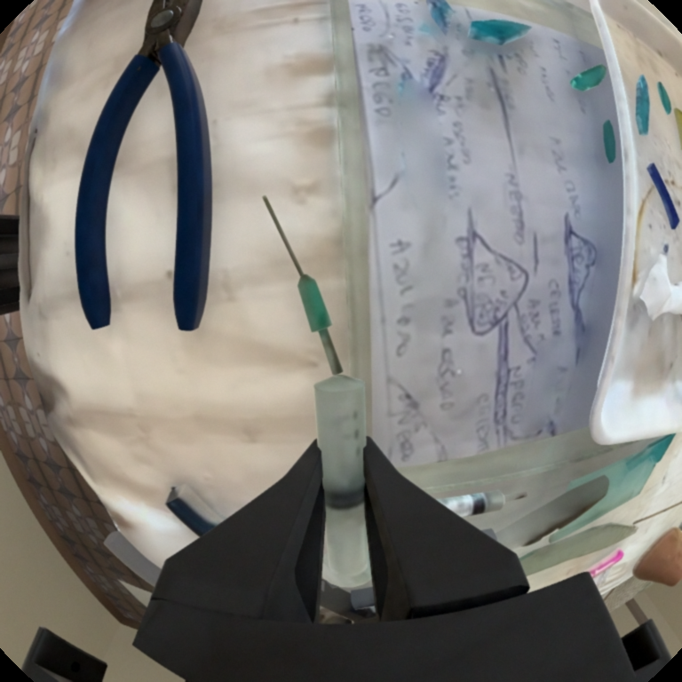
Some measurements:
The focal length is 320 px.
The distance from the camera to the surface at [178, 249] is 3.7 inches.
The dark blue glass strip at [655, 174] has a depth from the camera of 3.4 inches.
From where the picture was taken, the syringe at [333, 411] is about 3.5 inches away.
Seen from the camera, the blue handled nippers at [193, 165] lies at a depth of 3.4 inches.
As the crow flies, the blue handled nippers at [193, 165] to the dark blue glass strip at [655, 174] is 8.3 inches.
